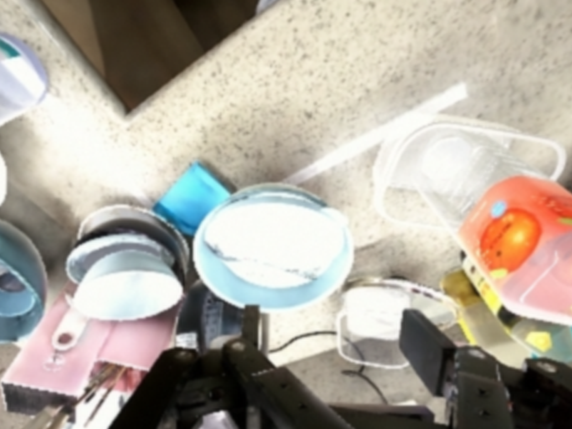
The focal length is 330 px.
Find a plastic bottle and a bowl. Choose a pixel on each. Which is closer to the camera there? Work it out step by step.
Plastic bottle: at (527, 272), depth ≈ 25.6 cm
Bowl: at (114, 282), depth ≈ 52.9 cm
Depths: 25.6 < 52.9
Answer: plastic bottle
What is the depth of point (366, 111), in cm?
41.2
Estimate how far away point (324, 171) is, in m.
0.465
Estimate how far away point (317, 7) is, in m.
0.348
